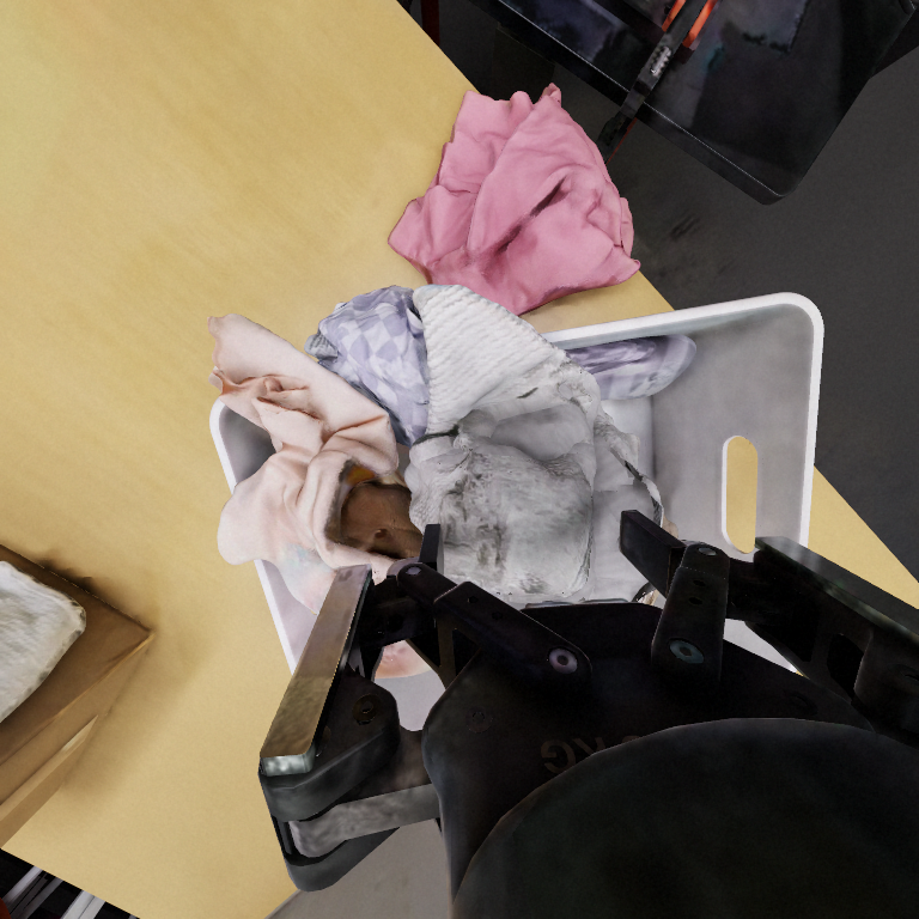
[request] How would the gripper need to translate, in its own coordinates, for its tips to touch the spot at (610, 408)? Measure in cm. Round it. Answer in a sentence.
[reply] 14 centimeters right, 4 centimeters up and 21 centimeters forward to get there.
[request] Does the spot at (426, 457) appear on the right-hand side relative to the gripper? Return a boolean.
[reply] False
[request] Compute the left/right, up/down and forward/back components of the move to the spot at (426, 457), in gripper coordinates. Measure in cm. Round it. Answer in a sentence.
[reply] Measured from the fingertips in the gripper's frame, the spot at (426, 457) lies 5 centimeters left, 3 centimeters up and 4 centimeters forward.
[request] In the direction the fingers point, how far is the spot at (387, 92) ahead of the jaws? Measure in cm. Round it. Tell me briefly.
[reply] Roughly 22 centimeters ahead of the tips.
